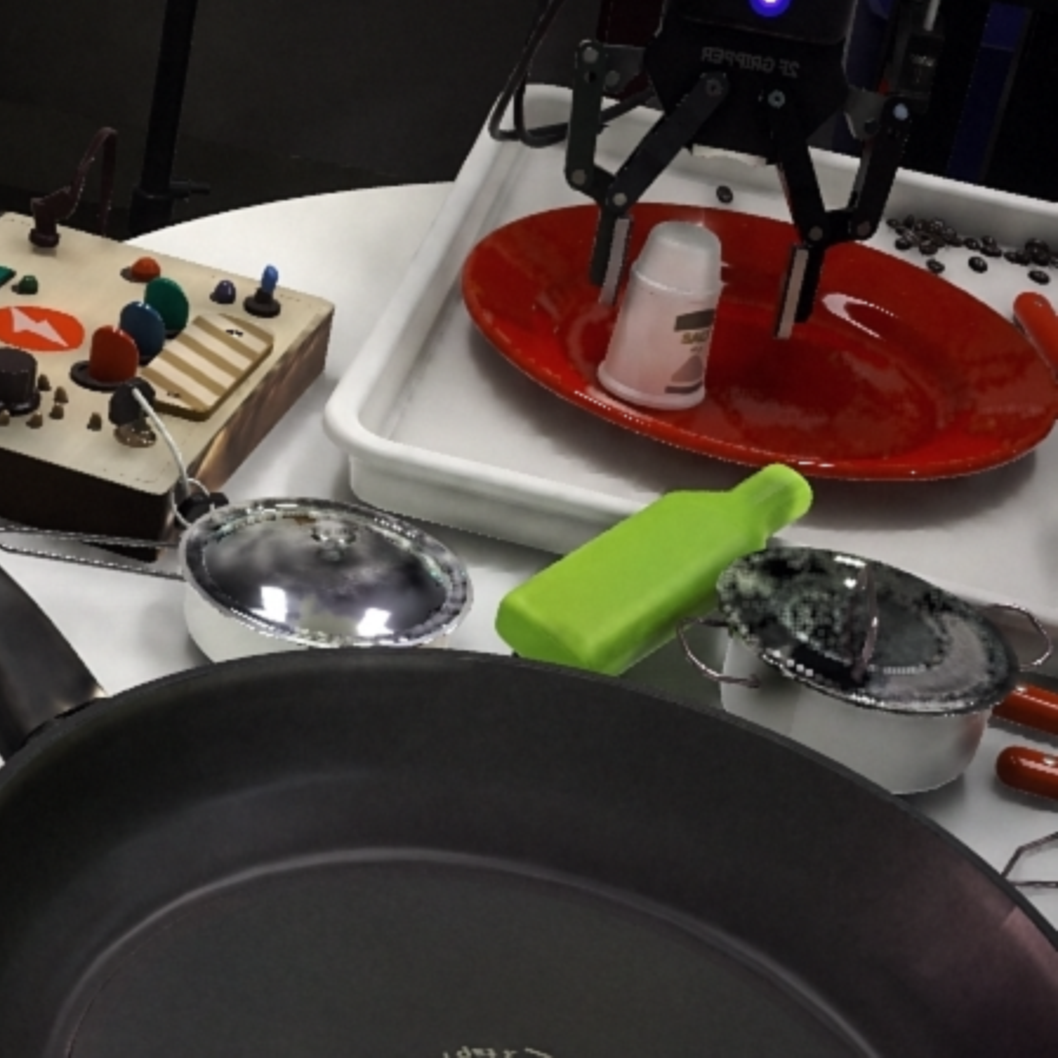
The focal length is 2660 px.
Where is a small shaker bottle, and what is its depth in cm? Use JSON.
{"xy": [679, 321], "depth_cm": 108.3}
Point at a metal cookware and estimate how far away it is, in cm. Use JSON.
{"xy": [896, 642], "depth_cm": 88.8}
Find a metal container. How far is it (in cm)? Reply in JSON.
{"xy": [873, 738], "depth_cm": 86.2}
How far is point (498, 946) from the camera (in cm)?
76.6
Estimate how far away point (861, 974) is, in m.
0.766
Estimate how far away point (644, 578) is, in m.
0.905
